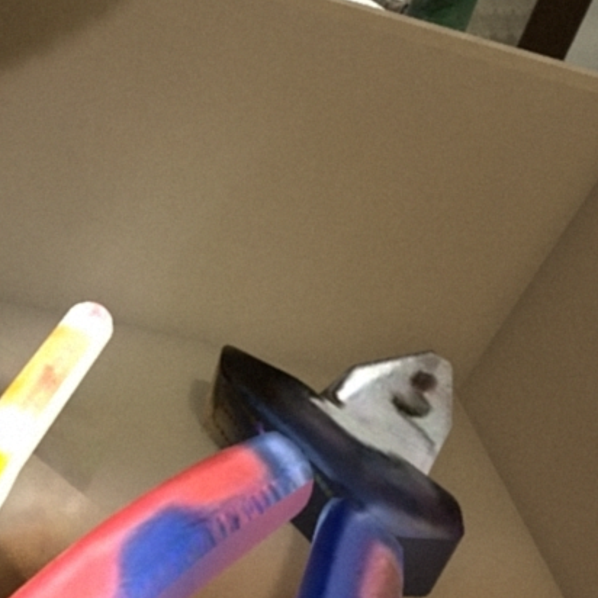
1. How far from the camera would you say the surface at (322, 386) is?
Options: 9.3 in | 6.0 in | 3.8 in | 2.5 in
9.3 in
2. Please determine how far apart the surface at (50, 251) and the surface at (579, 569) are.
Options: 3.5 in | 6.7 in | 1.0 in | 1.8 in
6.7 in
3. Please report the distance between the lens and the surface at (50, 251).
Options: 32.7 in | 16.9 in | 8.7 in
8.7 in
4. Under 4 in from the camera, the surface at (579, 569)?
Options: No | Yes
No
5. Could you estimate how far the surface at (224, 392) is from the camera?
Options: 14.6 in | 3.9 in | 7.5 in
7.5 in
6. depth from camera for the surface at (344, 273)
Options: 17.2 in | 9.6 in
9.6 in
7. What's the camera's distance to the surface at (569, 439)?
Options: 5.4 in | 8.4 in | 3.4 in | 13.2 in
8.4 in
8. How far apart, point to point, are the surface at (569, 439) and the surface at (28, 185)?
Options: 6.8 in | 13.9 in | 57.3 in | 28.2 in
6.8 in
